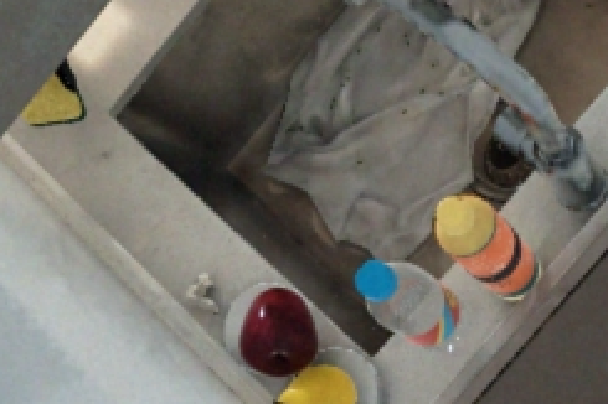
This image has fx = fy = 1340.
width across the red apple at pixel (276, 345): 7 centimetres.
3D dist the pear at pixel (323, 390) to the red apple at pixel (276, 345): 6 centimetres.
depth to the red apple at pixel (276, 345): 121 centimetres.
